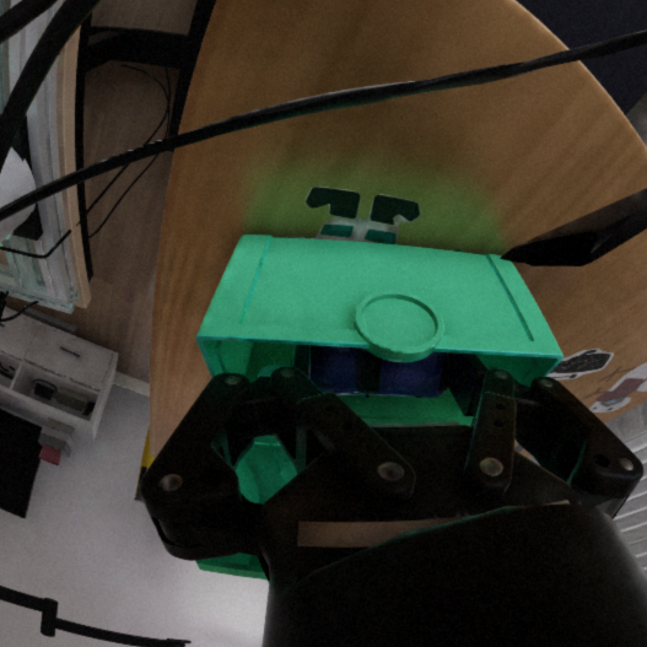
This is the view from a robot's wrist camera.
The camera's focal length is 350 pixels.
depth of the point at (425,415)
Measure in inches. Number only.
7.0
Can you measure the point at (437,632) to the point at (361,174) (inches)? Number only.
5.4
Say which is nearer to the lens: the point at (453,309) or the point at (437,632).
point at (437,632)
Can you tell if the point at (483,221) is more than 4.3 inches away from the camera? True or false?
True
In this picture, how far from the camera is the point at (346,406) (inches)? Number only.
3.7
Camera distance of the point at (519,334) (inches)? Number only.
4.8
